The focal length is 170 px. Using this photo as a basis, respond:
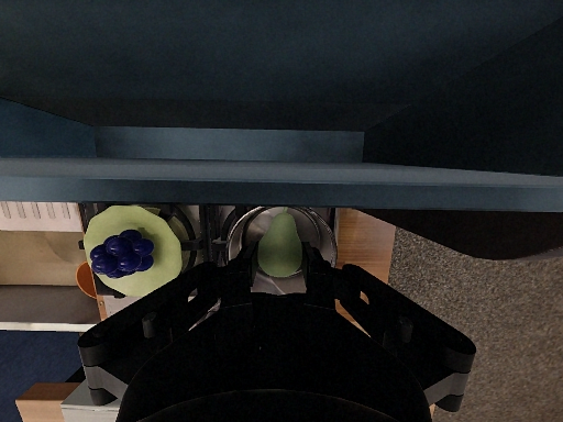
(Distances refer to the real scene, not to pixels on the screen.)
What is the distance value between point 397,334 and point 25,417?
0.575m

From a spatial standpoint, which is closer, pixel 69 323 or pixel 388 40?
pixel 388 40

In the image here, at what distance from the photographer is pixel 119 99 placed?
0.308 ft

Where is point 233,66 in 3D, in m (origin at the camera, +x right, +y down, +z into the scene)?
(-0.019, -0.056, 0.066)

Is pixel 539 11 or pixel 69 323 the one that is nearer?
pixel 539 11

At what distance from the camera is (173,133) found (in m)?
0.138

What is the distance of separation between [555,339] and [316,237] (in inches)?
65.39

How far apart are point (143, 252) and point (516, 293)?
4.830ft

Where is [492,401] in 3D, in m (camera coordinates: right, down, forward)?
(1.186, 1.075, 0.949)

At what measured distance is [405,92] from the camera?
0.267 ft

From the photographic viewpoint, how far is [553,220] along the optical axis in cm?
5.2

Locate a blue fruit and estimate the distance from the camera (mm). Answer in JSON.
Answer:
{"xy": [103, 256], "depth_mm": 140}

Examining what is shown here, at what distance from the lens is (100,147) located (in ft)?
0.459

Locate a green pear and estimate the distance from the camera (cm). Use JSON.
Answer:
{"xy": [272, 259], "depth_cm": 13.3}

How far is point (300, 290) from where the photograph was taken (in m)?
0.161

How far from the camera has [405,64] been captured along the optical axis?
0.206 ft

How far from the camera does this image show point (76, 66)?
0.067m

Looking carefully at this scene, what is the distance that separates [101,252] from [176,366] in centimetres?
15.8

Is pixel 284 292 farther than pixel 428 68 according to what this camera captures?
Yes
